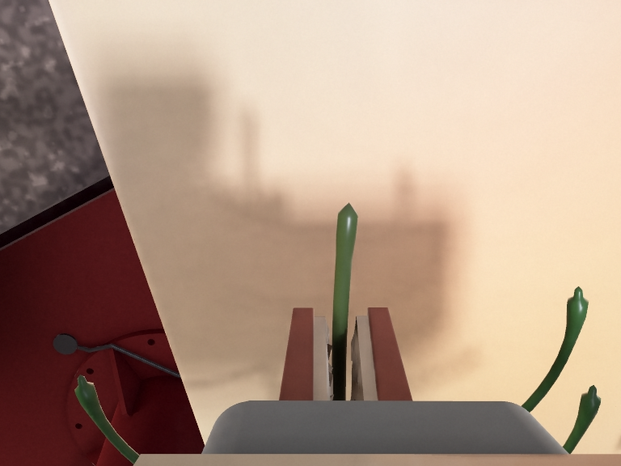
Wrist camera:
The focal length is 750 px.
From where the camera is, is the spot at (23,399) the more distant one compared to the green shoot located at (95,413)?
Yes
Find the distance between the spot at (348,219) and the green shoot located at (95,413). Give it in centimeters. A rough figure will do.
Roughly 6 cm.
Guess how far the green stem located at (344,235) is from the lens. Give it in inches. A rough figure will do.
About 5 in.
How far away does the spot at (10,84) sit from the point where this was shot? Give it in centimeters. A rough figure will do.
Close to 100 cm.
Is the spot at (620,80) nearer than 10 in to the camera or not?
Yes
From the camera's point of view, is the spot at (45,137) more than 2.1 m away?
No
